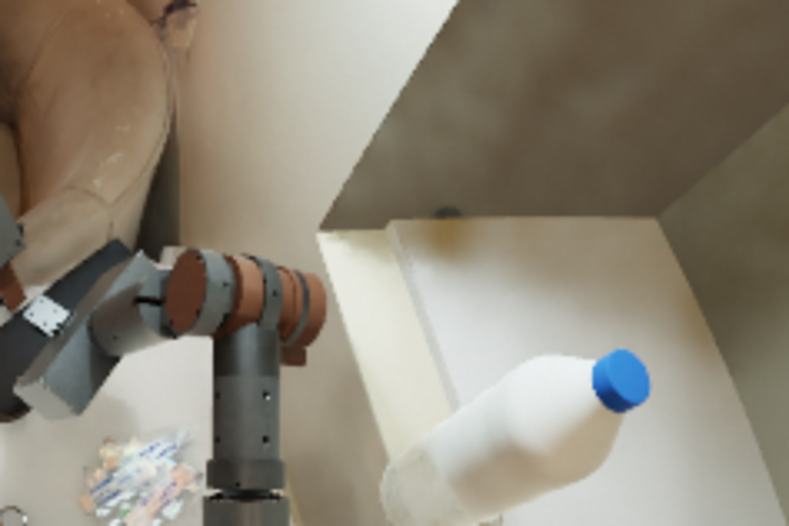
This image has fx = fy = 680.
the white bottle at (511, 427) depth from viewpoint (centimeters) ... 36.8
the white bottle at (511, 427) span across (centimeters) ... 7.0
